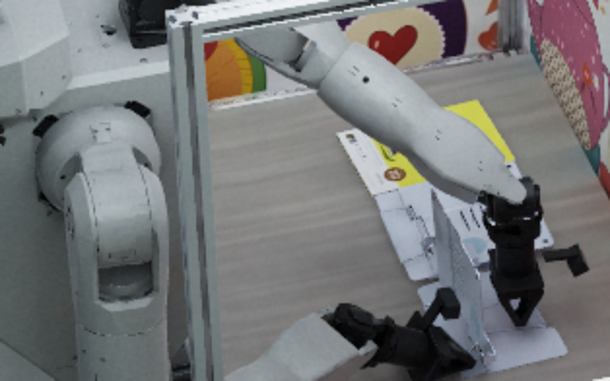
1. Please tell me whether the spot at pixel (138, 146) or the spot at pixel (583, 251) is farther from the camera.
the spot at pixel (583, 251)
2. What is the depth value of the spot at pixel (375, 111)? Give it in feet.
14.3 feet
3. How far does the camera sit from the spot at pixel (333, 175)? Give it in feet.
15.8 feet
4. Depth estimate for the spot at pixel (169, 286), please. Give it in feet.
13.3 feet
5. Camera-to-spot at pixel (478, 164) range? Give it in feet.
14.3 feet
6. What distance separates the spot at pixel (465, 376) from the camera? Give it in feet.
14.6 feet
